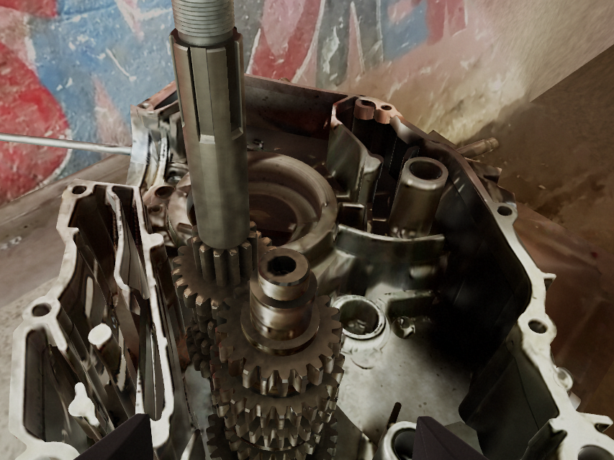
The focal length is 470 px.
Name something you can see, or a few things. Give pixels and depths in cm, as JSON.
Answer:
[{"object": "dark gear shaft", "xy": [274, 369], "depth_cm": 14.6}]

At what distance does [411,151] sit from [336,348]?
0.538 feet

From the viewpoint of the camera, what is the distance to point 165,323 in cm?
20.3

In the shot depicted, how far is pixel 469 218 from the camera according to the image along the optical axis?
0.880 ft

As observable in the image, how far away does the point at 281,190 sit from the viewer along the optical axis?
332mm

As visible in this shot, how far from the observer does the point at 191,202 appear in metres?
0.305

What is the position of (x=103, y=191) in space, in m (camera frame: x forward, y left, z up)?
(0.247, 0.108, 0.020)

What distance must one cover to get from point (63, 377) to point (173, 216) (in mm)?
107

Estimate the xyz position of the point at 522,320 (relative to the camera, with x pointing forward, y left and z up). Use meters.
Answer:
(0.197, -0.088, -0.037)

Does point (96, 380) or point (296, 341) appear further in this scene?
point (96, 380)

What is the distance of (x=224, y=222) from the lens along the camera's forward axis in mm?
174

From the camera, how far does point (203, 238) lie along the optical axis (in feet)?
0.603

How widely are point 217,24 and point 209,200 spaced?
0.061 metres

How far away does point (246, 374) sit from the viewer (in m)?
0.146

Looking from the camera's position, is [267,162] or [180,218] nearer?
[180,218]

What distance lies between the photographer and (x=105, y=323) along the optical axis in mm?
184

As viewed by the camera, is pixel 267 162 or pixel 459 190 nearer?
pixel 459 190

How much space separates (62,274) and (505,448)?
0.205m
